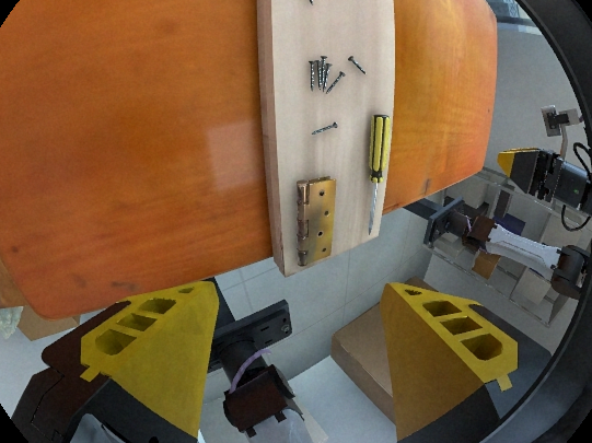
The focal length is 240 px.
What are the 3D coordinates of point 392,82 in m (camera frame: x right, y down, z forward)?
(0.120, -0.172, 0.251)

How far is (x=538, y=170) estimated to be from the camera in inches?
7.72

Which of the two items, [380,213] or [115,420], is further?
[380,213]

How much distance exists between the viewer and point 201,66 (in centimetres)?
17.6

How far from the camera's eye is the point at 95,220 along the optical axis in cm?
18.1

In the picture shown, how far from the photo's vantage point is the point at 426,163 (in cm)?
43.2

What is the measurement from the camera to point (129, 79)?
0.148 metres

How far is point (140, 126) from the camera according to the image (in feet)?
0.567

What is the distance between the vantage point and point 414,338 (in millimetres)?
63

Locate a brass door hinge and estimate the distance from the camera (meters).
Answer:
(315,199), 0.251 meters

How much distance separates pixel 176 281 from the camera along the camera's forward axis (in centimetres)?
25.8

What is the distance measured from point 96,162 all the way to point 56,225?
3.24 inches

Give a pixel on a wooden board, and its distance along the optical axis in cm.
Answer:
[262, 90], 21.1 cm

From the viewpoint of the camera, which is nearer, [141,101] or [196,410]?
[196,410]

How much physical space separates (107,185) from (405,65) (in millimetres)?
420

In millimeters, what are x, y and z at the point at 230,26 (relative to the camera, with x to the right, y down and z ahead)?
(-62, -181, 169)

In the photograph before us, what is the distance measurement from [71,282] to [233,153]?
9.43 inches

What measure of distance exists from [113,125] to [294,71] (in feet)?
0.558

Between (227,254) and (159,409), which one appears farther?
(227,254)
